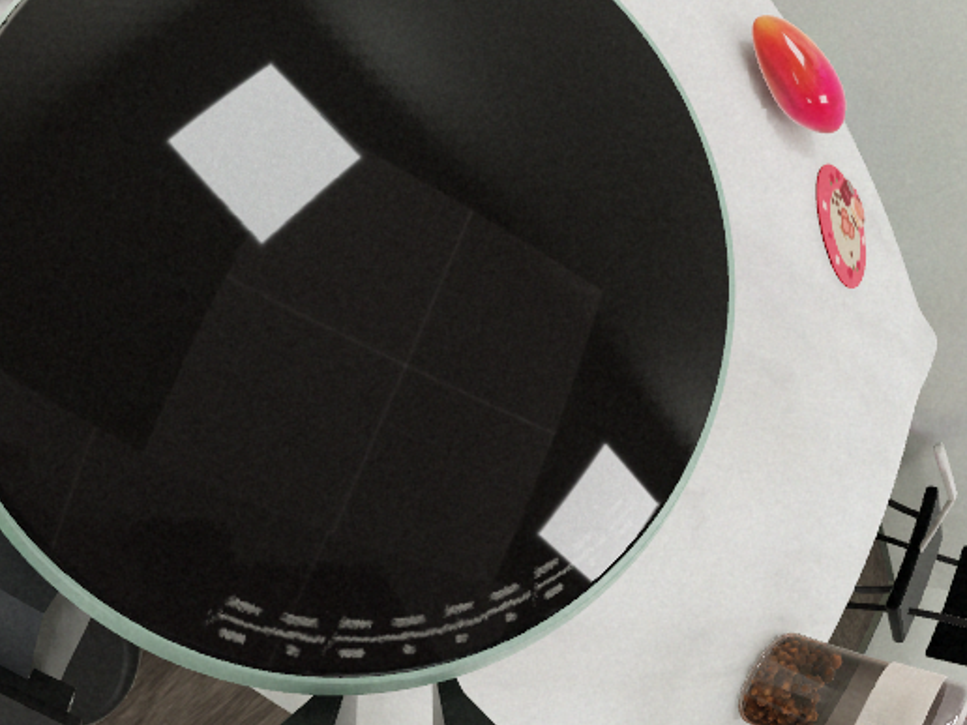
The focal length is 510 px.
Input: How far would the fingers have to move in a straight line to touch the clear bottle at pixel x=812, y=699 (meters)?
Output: 0.311 m.
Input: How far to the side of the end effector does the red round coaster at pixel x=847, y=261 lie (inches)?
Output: 14.8 in to the right.
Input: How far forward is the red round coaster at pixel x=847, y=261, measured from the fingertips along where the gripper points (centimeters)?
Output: 16.9 cm.
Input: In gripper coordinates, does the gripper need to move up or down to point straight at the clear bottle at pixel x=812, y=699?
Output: Down.
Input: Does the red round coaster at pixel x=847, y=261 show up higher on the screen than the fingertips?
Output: Yes.
